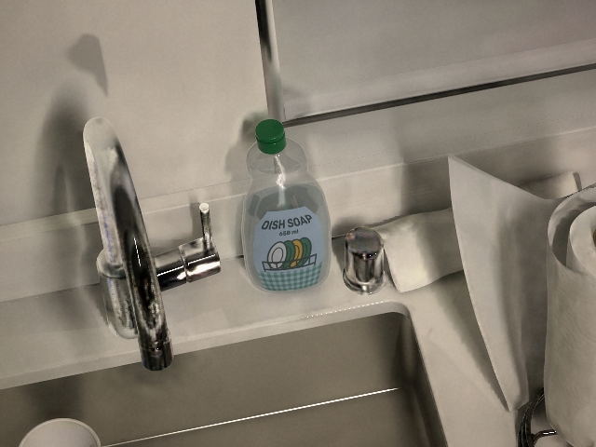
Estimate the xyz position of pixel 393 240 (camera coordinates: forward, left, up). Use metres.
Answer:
(2.238, -0.101, -0.018)

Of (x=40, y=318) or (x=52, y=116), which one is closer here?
(x=52, y=116)

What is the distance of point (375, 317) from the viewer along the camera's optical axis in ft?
7.410

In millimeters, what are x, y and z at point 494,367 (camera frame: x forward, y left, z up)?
(2104, -197, -144)

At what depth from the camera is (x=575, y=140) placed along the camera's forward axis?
2.248m

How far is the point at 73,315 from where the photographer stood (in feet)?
7.395

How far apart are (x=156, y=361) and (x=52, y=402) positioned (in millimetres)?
369

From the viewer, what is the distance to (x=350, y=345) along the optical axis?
2289 millimetres

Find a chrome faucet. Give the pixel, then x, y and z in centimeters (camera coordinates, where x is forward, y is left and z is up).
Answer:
(204, 264), at (219.1, 9.7, -4.3)

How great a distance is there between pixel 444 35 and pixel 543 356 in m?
0.362

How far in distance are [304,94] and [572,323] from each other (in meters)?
0.476

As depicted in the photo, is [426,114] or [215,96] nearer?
[215,96]

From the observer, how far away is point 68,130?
2117mm

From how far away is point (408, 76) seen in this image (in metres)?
2.253

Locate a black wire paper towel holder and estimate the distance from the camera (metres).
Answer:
(525, 425), 2.091 metres

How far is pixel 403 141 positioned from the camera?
224.2 centimetres

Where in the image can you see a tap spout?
(114, 206)

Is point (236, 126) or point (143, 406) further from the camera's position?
point (143, 406)

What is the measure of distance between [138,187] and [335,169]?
0.684ft

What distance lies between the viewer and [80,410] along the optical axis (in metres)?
2.284

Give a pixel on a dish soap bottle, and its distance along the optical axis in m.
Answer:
(285, 207), 2.156 m
